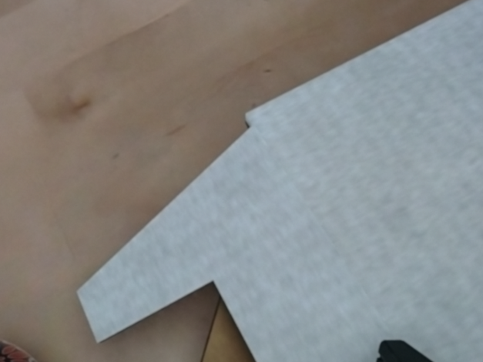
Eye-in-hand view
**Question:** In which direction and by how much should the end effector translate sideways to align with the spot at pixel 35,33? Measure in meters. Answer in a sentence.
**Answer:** In the left-right direction, the spot at pixel 35,33 is displaced from the claw by 0.083 meters to the left.

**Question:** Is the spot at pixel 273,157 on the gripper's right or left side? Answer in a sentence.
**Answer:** Horizontally, the spot at pixel 273,157 is offset from the gripper to the right.

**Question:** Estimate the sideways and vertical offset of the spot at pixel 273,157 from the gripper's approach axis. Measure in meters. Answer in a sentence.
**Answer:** In the gripper's own frame, pointing the fingers straight at the spot at pixel 273,157 calls for a shift of 0.023 meters to the right and 0.027 meters up.

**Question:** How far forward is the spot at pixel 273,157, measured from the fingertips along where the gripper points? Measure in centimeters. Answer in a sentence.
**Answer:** The gripper's remaining advance to be level with the spot at pixel 273,157 is 5.2 centimeters.

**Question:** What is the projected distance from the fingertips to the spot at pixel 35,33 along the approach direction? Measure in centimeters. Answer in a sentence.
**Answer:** Along where the gripper points, the separation between its tips and the spot at pixel 35,33 is 16.6 centimeters.

